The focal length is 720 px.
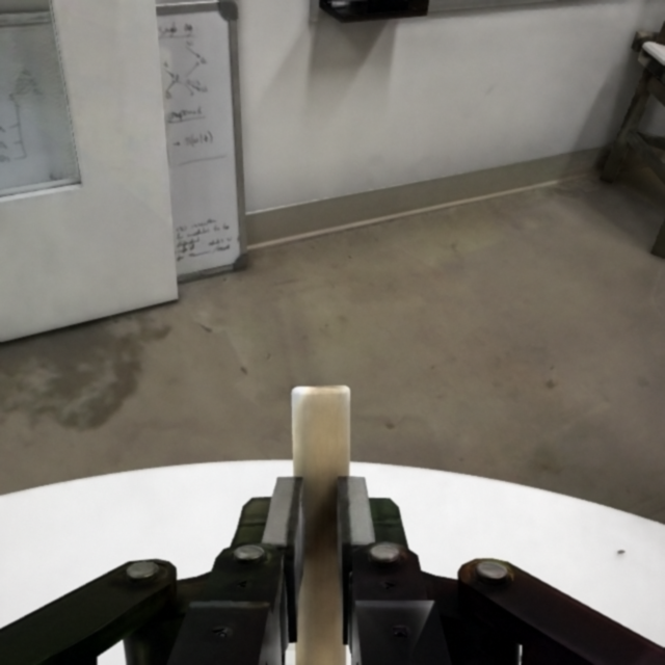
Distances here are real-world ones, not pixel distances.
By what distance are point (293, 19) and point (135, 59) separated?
398 mm

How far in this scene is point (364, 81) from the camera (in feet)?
5.506

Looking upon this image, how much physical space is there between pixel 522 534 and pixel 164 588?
0.271 meters

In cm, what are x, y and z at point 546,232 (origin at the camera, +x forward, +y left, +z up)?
(198.7, -58.7, 27.6)

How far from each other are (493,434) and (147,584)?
52.30 inches

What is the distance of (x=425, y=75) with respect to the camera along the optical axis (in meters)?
1.745

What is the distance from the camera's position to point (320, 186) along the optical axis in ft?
5.932

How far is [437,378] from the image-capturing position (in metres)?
1.505

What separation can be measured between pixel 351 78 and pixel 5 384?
996mm

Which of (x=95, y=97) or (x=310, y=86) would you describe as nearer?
(x=95, y=97)

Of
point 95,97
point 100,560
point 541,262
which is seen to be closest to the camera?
point 100,560

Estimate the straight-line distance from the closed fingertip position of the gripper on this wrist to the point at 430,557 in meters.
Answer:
0.185

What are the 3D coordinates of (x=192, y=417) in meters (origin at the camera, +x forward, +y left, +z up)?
(1.370, 0.265, -0.160)

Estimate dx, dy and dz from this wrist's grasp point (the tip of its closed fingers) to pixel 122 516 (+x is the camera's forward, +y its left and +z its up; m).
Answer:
(0.171, 0.098, -0.044)

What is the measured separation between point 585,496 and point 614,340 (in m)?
0.483

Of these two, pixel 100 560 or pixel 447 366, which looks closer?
pixel 100 560

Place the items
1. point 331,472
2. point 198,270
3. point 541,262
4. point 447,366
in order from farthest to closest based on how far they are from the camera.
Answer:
point 541,262
point 198,270
point 447,366
point 331,472

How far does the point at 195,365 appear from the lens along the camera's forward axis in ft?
4.850

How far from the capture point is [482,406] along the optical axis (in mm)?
1452

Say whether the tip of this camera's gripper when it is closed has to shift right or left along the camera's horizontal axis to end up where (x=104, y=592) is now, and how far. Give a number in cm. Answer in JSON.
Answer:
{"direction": "left", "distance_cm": 3.5}

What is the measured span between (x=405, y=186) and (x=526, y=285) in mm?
420

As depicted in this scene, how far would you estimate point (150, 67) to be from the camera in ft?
4.225

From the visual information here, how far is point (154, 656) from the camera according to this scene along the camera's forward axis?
12.1 centimetres

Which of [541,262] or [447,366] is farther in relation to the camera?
[541,262]

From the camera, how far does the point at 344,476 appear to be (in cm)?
17.1

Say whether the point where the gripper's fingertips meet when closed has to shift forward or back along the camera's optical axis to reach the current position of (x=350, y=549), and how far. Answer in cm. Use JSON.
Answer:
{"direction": "back", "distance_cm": 3.8}

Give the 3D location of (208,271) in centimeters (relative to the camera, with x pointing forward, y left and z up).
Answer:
(170.9, 29.4, 14.4)
